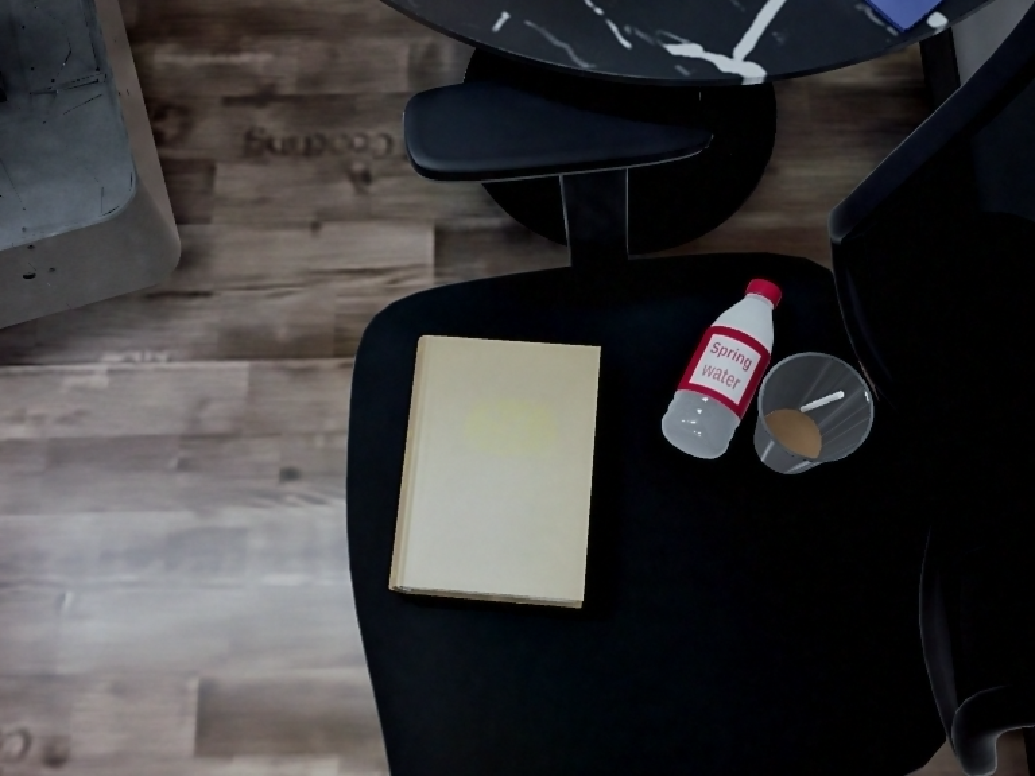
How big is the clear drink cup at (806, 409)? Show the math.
True size ≈ 9.8 cm
Edge pixels: (756, 427), (869, 389)
Apparent size = sqrt((869 - 756)^2 + (427 - 389)^2) = 119 px
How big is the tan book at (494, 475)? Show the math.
True size ≈ 22.7 cm
Edge pixels: (485, 600), (505, 341)
Apparent size = sqrt((505 - 485)^2 + (600 - 341)^2) = 260 px
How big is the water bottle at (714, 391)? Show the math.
True size ≈ 15.8 cm
Edge pixels: (684, 452), (763, 296)
Apparent size = sqrt((763 - 684)^2 + (452 - 296)^2) = 175 px
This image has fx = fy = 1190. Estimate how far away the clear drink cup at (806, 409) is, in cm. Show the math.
Depth = focal length * true size / apparent size = 1190 * 9.8 / 119 = 98.0 cm
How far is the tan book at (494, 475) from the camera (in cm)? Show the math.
Depth = focal length * true size / apparent size = 1190 * 22.7 / 260 = 103.9 cm
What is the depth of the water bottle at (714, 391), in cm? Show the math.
Depth = focal length * true size / apparent size = 1190 * 15.8 / 175 = 107.4 cm
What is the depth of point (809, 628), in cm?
102.4
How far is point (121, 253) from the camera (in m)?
1.428
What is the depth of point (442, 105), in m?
0.928
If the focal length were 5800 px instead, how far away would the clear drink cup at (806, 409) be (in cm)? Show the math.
Depth = focal length * true size / apparent size = 5800 * 9.8 / 119 = 477.6 cm
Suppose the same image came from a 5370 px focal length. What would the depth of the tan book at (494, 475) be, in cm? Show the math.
Depth = focal length * true size / apparent size = 5370 * 22.7 / 260 = 468.8 cm
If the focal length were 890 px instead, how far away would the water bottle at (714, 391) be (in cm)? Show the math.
Depth = focal length * true size / apparent size = 890 * 15.8 / 175 = 80.4 cm
